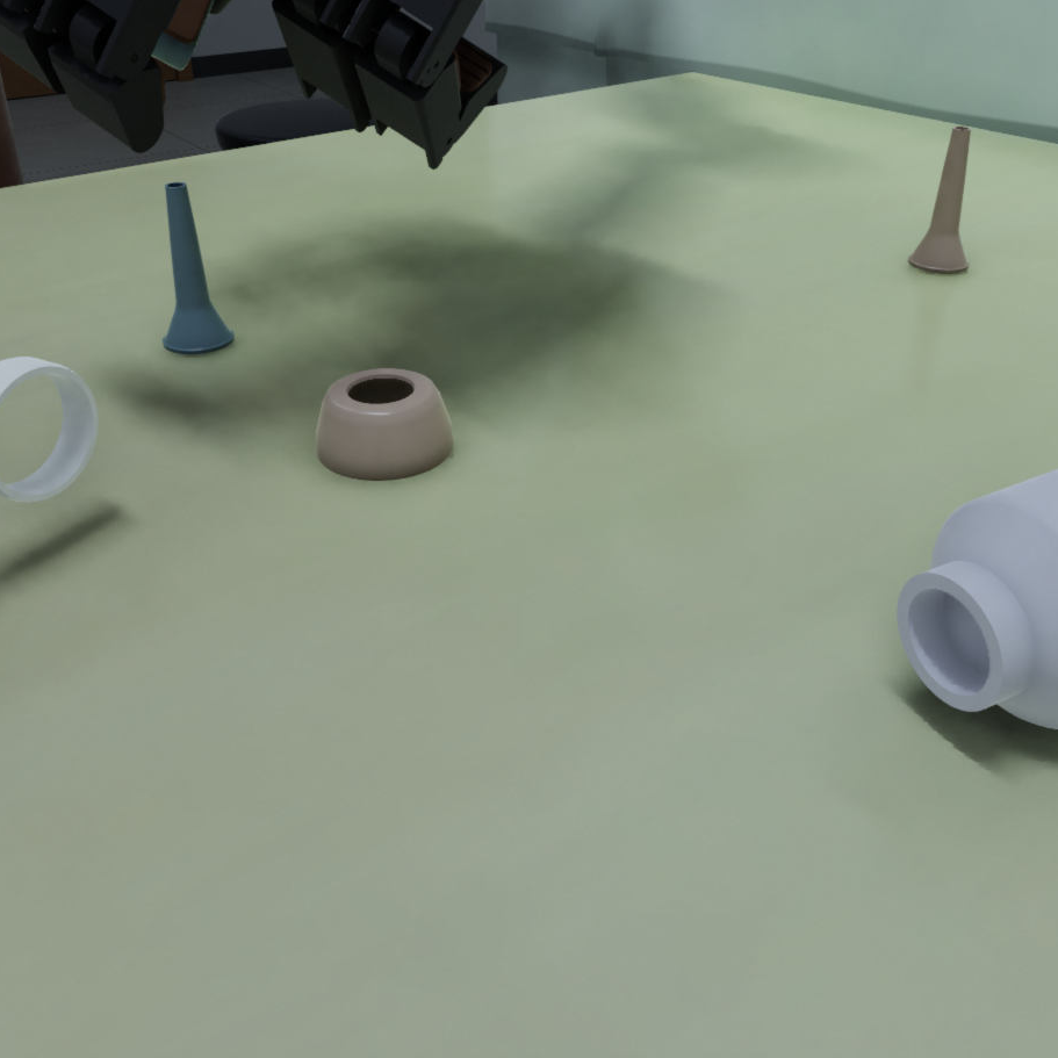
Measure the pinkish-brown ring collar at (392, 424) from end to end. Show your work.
Real size ≈ 3.6 cm
Endpoints: (317, 424), (451, 424)
Apparent size = 451 - 317 = 134 px
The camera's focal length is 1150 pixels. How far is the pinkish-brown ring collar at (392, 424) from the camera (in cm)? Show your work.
Depth = focal length * real size / apparent size = 1150 * 3.6 / 134 = 30.9 cm
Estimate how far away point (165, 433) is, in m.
0.324
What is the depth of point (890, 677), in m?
0.232
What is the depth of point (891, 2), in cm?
67.8
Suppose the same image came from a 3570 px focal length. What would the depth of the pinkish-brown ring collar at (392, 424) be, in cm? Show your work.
Depth = focal length * real size / apparent size = 3570 * 3.6 / 134 = 95.9 cm
